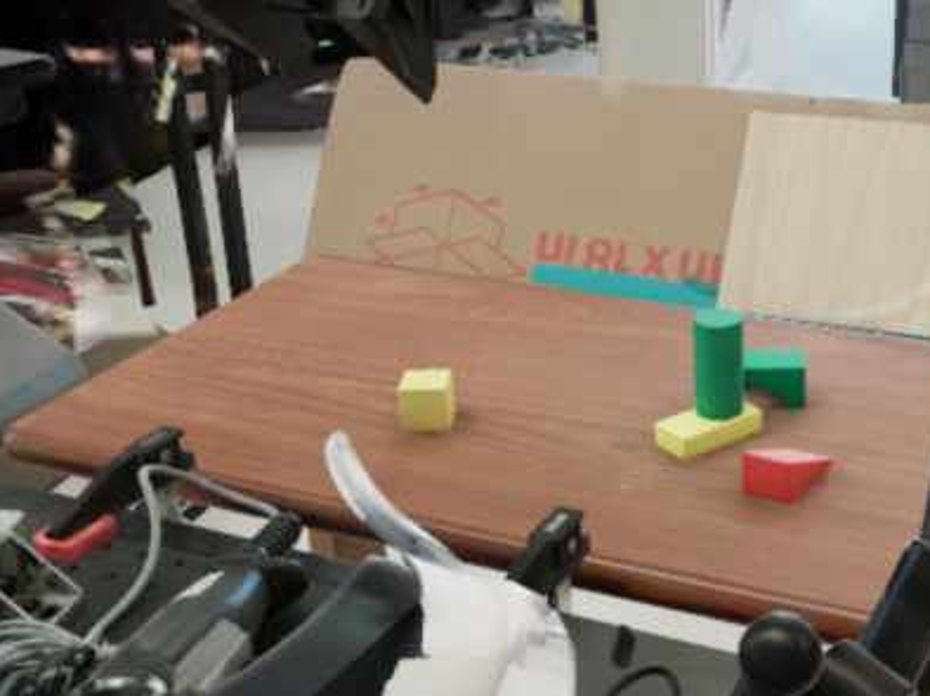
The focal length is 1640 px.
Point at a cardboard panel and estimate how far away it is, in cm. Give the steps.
Position in the image: (473, 147)
Opposite edges: (655, 278), (672, 83)
Span in pixels = √((672 - 655)² + (278 - 83)²) = 196 px
Real span ≈ 15.1 cm
Distance = focal length × real span / span in pixels = 1640 × 15.1 / 196 = 126.3 cm
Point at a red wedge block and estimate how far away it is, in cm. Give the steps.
Position in the image: (780, 468)
Opposite edges: (741, 466), (813, 481)
Span in pixels = √((813 - 741)² + (481 - 466)²) = 74 px
Real span ≈ 4.4 cm
Distance = focal length × real span / span in pixels = 1640 × 4.4 / 74 = 97.5 cm
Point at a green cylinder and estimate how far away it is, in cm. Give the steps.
Position in the image: (716, 371)
Opposite edges: (717, 309), (717, 419)
Span in pixels = 419 - 309 = 110 px
Real span ≈ 6.6 cm
Distance = focal length × real span / span in pixels = 1640 × 6.6 / 110 = 98.4 cm
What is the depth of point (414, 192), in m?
1.34
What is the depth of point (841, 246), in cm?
119.0
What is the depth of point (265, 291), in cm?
123.8
